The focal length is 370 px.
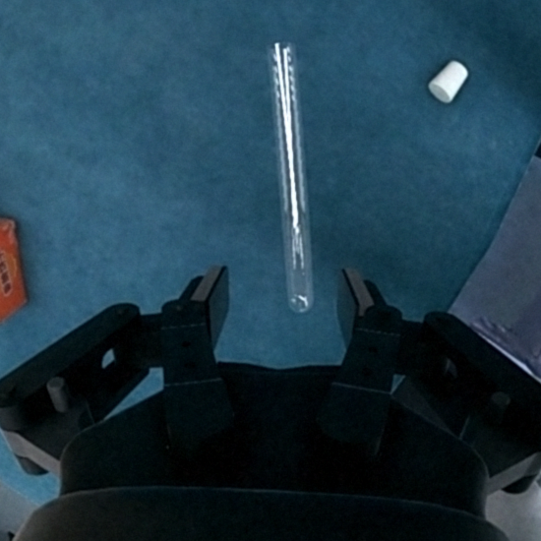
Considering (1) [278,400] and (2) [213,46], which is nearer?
(1) [278,400]

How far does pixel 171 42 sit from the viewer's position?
222 millimetres

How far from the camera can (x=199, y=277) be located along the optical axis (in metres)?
0.150

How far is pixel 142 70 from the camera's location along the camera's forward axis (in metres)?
0.230

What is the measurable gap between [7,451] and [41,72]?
21.44 inches

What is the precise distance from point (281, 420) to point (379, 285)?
231 millimetres

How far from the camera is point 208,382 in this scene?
0.070m

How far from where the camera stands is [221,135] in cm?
24.7

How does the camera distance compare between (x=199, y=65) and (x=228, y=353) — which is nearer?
(x=199, y=65)

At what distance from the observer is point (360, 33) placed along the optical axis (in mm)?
214

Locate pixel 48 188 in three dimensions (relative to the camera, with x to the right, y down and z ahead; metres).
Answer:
(-0.191, -0.065, 0.267)

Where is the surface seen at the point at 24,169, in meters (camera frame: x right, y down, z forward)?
(-0.218, -0.082, 0.262)

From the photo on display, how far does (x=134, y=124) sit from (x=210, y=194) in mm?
80

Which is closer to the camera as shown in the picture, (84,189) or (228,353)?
(84,189)

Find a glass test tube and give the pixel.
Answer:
(295, 191)

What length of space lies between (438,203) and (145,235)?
232 mm

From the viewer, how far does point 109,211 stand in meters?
0.273

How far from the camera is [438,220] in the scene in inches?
10.36
